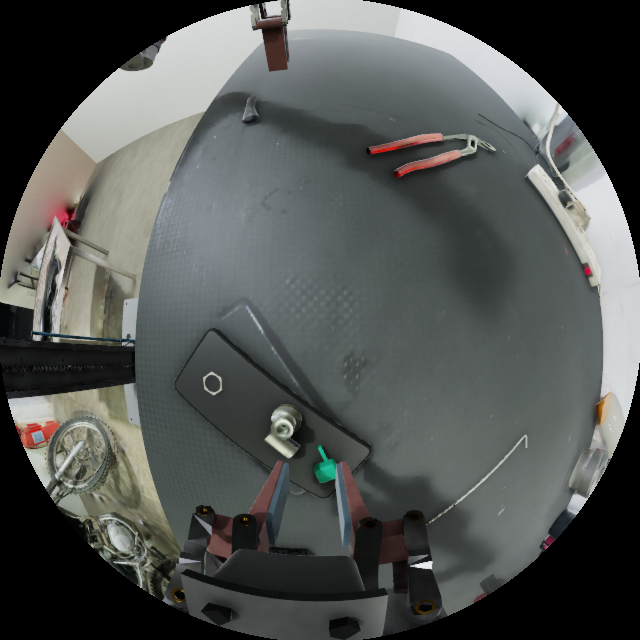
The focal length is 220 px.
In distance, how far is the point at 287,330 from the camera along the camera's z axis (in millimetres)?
187

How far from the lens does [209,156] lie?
0.212 metres

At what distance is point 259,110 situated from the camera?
225mm

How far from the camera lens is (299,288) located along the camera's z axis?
19.1 centimetres

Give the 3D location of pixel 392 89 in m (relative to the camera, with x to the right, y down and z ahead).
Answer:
(0.137, -0.436, 0.240)

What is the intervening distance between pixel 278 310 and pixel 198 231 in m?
0.126

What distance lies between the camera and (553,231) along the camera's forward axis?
0.688 feet

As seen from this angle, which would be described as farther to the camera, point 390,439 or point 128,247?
point 128,247

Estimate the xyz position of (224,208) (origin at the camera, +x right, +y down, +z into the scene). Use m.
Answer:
(-0.102, -0.119, 0.201)

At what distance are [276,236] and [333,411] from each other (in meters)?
0.167

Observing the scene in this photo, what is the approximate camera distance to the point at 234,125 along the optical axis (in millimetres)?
220

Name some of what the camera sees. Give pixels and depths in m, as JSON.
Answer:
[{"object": "long white strip", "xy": [534, 188], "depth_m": 0.215}, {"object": "red handled pliers", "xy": [429, 163], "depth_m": 0.200}]

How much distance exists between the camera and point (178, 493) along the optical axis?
0.163 meters

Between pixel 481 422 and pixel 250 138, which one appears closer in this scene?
pixel 481 422

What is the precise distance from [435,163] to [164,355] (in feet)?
1.239

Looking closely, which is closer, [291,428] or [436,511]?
[291,428]

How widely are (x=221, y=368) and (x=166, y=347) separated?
2.83 inches

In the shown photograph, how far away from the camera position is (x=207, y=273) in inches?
7.57
